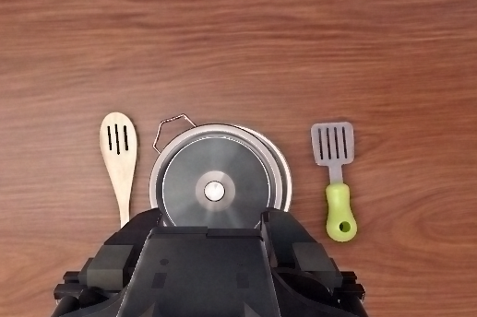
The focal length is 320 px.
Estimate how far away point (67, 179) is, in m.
0.28
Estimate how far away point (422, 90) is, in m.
0.28
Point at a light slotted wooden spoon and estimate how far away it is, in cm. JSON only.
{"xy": [125, 177], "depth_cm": 27.4}
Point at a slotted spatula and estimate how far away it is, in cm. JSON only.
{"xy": [336, 205], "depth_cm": 26.4}
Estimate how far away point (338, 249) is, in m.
0.28
